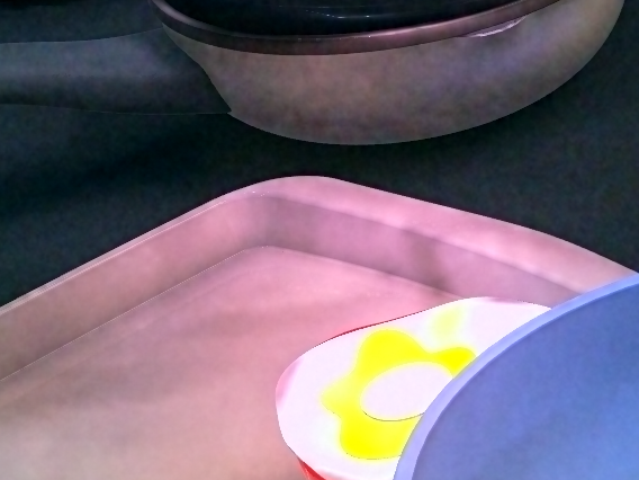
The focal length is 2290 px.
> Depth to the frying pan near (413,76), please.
51.4 cm.
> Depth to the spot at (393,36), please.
50.8 cm.
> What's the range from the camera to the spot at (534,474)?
36.3 cm.
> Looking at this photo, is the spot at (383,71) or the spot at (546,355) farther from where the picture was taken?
The spot at (383,71).
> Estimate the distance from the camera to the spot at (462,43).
51.1 cm.
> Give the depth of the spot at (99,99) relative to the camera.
53.5 cm.
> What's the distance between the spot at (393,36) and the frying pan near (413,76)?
1.2 cm.
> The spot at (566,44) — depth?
52.7 cm.
